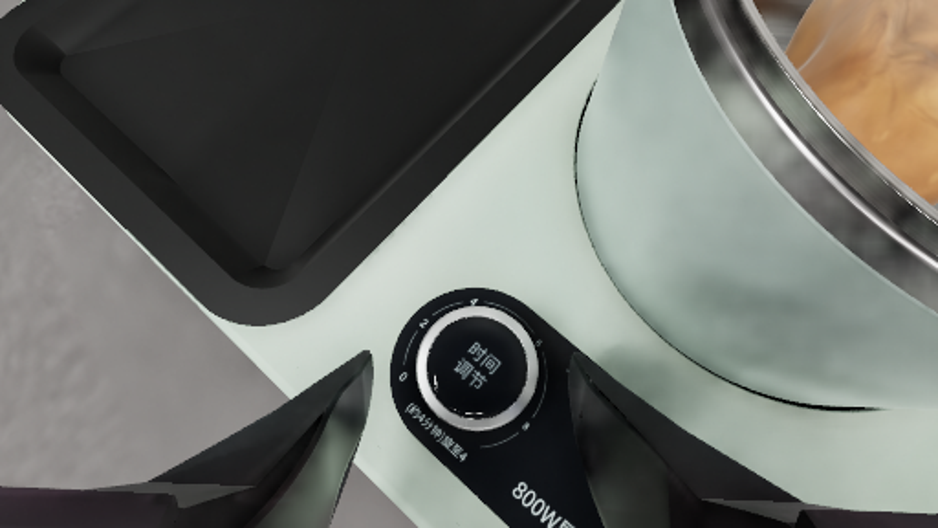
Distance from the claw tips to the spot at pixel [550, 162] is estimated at 0.079m.
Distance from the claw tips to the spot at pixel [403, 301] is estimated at 0.035m.
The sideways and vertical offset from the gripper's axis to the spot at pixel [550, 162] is 0.028m to the right and 0.046m up.
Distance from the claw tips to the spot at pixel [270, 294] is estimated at 0.069m.
